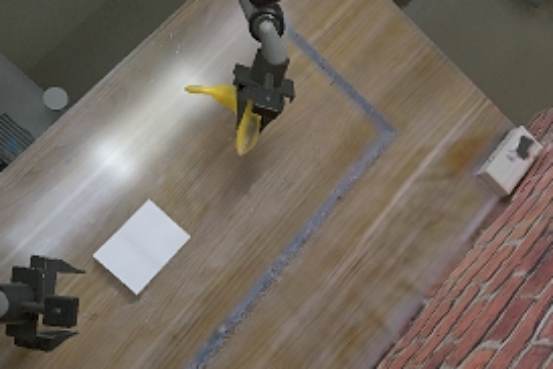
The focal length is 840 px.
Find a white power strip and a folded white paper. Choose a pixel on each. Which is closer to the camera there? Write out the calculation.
White power strip: at (509, 153), depth ≈ 176.9 cm
Folded white paper: at (128, 252), depth ≈ 149.0 cm
Depths: 149.0 < 176.9
Answer: folded white paper
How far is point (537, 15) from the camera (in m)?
2.986
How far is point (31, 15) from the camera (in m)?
2.357
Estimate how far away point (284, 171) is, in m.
1.633
